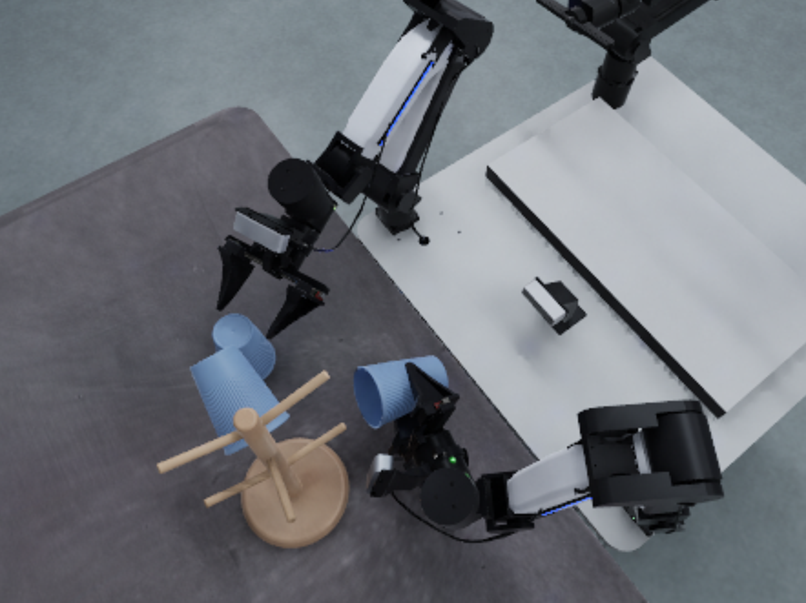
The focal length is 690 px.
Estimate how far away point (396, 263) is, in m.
1.14
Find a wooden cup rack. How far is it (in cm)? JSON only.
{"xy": [310, 492], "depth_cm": 94.3}
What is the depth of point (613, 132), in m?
1.25
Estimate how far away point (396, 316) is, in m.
1.09
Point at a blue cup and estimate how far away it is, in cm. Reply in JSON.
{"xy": [382, 392], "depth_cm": 85.2}
